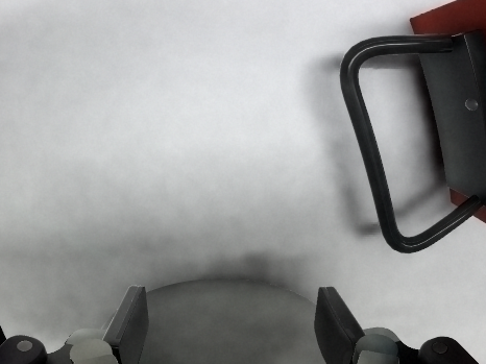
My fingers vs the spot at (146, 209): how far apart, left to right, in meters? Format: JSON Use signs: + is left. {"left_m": 0.042}
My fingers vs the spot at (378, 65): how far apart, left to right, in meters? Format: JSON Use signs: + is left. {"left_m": -0.078}
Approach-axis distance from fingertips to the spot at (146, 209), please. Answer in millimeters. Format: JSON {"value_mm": 38}
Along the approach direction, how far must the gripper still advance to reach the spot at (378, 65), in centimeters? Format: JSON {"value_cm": 4.0}
